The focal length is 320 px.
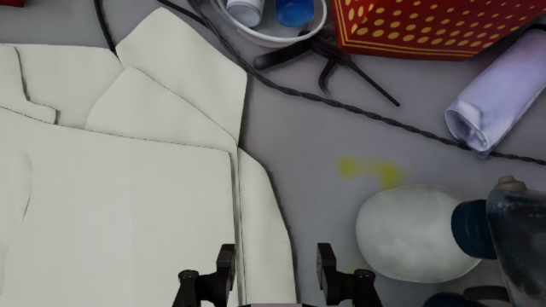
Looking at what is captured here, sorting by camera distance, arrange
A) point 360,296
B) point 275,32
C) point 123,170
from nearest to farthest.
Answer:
point 360,296 → point 123,170 → point 275,32

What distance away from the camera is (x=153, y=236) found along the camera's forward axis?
0.851 feet

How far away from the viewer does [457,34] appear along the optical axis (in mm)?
368

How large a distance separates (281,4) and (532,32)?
1.208 ft

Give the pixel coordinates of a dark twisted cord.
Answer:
(193, 2)

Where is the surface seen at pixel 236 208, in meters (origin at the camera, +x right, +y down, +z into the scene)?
(-0.033, 0.051, 0.290)

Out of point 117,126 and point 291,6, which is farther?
point 291,6

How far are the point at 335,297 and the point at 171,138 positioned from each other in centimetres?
20.5

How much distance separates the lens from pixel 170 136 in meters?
0.291

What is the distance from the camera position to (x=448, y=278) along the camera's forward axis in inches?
10.21

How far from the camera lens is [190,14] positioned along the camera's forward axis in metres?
0.343

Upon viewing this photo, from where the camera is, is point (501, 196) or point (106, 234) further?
point (106, 234)

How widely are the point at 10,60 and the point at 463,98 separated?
467 millimetres

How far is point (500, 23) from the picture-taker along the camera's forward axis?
0.355m

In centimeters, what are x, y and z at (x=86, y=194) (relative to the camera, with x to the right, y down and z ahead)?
(-15.2, 3.3, 25.7)

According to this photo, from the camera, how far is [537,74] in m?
0.404

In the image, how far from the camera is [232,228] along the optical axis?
0.913ft

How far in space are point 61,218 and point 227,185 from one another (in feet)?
0.435

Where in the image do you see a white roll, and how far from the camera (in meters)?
(522,74), 0.396 meters
